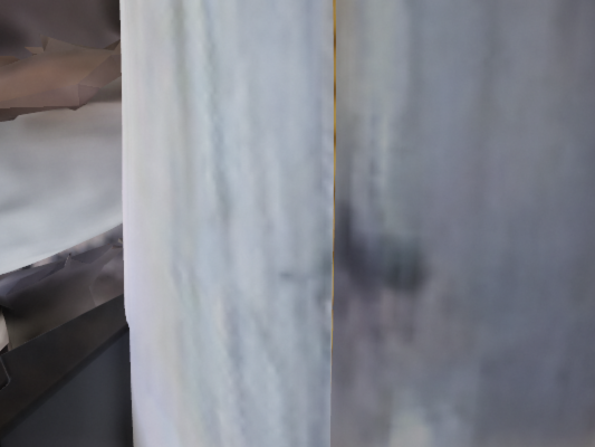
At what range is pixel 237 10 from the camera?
0.061 meters

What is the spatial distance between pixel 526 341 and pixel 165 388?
0.042 metres

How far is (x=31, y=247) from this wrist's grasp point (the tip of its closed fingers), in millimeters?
97

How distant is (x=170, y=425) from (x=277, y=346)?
0.072 feet

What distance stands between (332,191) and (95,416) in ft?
0.134

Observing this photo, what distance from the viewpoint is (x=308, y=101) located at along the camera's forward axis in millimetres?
60

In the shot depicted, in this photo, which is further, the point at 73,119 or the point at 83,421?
the point at 73,119

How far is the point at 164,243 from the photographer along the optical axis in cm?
7.4

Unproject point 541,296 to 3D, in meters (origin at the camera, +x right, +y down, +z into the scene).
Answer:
(0.023, 0.007, 0.061)

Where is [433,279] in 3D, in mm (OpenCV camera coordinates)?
(13, 5, 61)

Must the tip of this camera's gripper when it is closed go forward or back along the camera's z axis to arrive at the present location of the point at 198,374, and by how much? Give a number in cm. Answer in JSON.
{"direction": "back", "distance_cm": 3.6}

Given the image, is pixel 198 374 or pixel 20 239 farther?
pixel 20 239

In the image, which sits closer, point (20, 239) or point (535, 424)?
point (535, 424)

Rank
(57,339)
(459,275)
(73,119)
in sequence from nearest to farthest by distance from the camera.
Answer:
1. (459,275)
2. (57,339)
3. (73,119)

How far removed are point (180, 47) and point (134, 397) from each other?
47 millimetres

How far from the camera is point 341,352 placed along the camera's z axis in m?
0.066

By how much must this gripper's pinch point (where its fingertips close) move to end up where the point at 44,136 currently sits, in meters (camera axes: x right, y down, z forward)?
(-0.070, -0.036, 0.042)

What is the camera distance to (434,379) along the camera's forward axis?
6.4cm

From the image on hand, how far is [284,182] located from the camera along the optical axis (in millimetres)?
63

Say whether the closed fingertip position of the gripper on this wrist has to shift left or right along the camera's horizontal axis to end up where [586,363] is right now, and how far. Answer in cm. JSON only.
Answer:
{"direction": "right", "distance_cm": 1.8}

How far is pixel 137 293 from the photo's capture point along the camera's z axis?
3.17 inches

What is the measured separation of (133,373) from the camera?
3.38 inches

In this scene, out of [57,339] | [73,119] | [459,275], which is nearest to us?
[459,275]

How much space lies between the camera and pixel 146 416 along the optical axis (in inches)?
3.28

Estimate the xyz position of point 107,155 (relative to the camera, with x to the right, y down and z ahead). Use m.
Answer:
(-0.045, -0.016, 0.157)
